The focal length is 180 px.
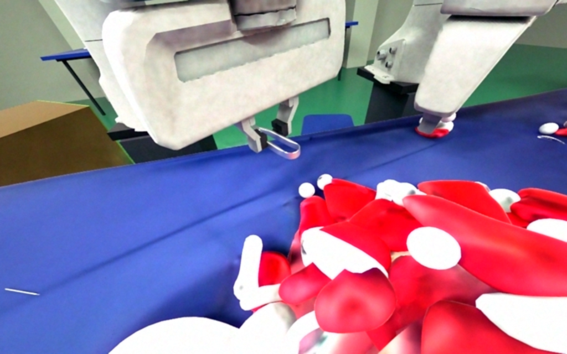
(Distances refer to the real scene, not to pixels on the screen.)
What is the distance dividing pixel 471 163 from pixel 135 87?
344 mm

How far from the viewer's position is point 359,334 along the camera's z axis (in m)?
0.093

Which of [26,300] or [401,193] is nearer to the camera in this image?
[401,193]

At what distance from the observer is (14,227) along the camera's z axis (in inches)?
8.37

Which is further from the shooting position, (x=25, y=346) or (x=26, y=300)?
(x=26, y=300)

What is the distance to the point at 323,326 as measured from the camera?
8.0 centimetres

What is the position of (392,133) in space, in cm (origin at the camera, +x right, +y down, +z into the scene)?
(17.7, -7.1, 30.1)

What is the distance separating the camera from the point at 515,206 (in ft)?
0.356

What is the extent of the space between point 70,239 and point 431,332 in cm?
30.4

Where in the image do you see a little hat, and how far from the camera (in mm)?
[546, 130], 262 mm

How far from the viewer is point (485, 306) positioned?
62 millimetres

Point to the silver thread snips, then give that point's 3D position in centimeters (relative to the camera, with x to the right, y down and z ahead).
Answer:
(274, 148), at (-0.9, -3.0, 19.2)

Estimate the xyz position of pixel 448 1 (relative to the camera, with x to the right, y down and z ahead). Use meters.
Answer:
(0.131, -0.140, 0.147)

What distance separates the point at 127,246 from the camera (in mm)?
182

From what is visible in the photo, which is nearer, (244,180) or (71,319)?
(71,319)

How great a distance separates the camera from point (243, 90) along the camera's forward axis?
13.9 cm

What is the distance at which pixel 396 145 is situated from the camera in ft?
0.901

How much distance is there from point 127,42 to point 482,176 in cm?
33.5

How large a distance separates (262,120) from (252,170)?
1850 millimetres
